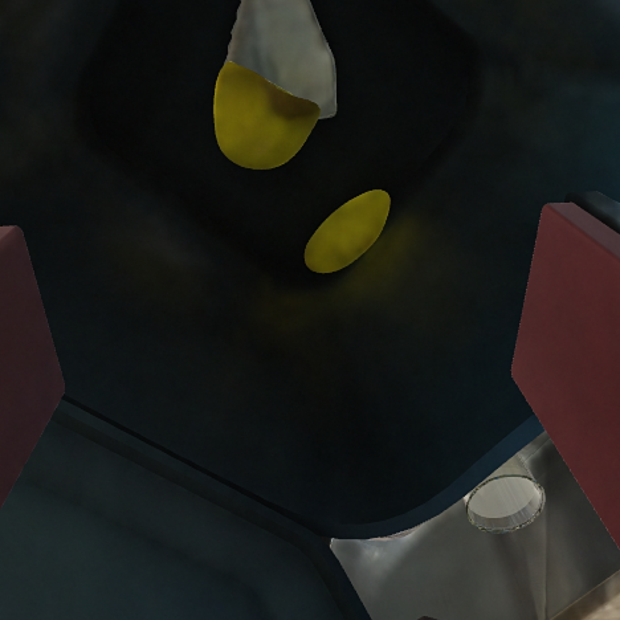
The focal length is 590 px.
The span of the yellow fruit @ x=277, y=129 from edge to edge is 4.2 centimeters.
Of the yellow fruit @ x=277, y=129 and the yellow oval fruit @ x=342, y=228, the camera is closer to the yellow fruit.
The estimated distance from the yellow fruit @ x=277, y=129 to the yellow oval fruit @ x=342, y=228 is 6.4 centimeters.
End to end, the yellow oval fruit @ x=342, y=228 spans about 5.4 centimeters.
